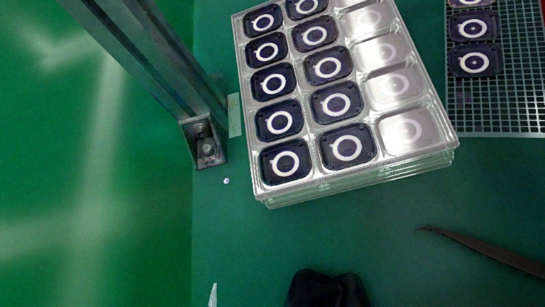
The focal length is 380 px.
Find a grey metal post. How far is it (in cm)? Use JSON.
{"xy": [136, 45], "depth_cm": 28.9}
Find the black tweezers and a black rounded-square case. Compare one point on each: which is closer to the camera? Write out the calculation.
Black tweezers: at (508, 256), depth ≈ 26.7 cm
Black rounded-square case: at (295, 163), depth ≈ 31.1 cm
Depths: 26.7 < 31.1
Answer: black tweezers
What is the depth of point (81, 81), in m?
0.54
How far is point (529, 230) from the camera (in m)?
0.28
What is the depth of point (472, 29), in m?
0.36
